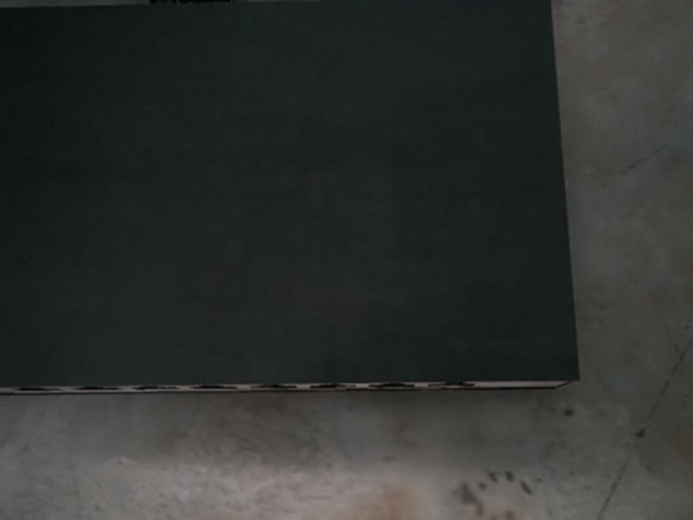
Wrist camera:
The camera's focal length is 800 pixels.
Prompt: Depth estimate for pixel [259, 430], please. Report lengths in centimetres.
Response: Roughly 21.0 centimetres.

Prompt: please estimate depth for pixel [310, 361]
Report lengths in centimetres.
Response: Around 18.7 centimetres.

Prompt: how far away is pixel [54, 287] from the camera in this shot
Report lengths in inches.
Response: Looks like 7.6 inches.

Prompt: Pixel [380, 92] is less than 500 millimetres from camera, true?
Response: Yes.

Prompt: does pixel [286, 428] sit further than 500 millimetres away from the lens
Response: No.

